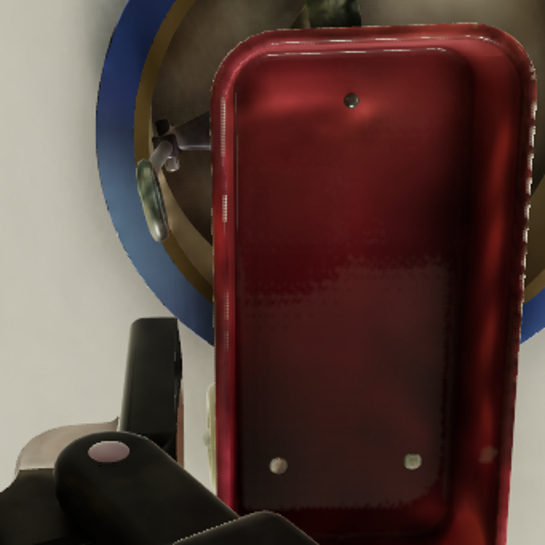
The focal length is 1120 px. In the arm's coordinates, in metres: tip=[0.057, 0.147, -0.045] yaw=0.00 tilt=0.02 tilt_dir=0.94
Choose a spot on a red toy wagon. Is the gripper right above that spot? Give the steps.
Red toy wagon: at (381, 159)
Spot straight below the gripper: (376, 282)
Error right in the image ≈ 0.001 m
Error up in the image ≈ 0.022 m
Image right, in the arm's axes = (cos(yaw), sin(yaw)) = (cos(0.00), sin(0.00)) = (1.000, 0.000)
Image up, in the arm's axes = (-sin(yaw), cos(yaw)) = (0.000, 1.000)
Move = error right × image right + error up × image up = 0.001 × (1.000, 0.000) + 0.022 × (0.000, 1.000) = (0.001, 0.022) m
New position = tip + move = (0.057, 0.147) + (0.001, 0.022) = (0.058, 0.169) m
Length of the move = √(0.001² + 0.022²) = 0.022 m
Lined up (within 0.02 m)? 0.022 ≥ 0.02, so no
